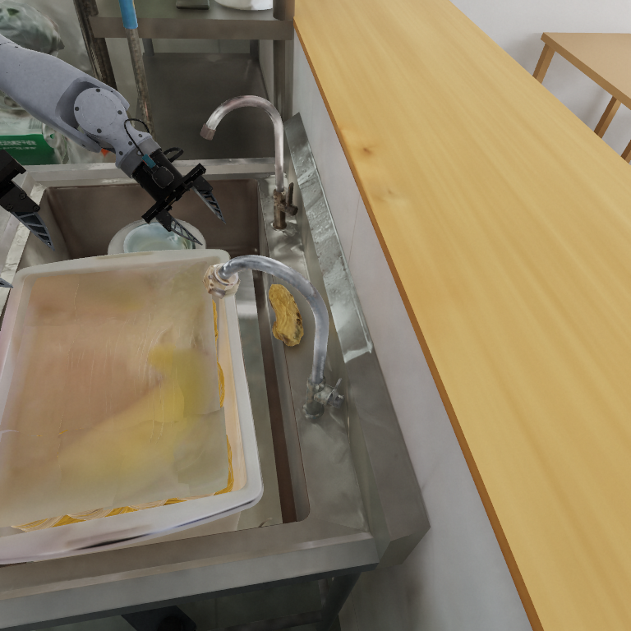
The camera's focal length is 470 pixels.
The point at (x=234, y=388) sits 733 millimeters from the camera.
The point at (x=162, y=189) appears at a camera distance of 807 millimeters.
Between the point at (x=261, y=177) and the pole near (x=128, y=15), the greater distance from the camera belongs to the point at (x=261, y=177).
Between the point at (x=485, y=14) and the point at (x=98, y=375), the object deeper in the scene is the point at (x=485, y=14).
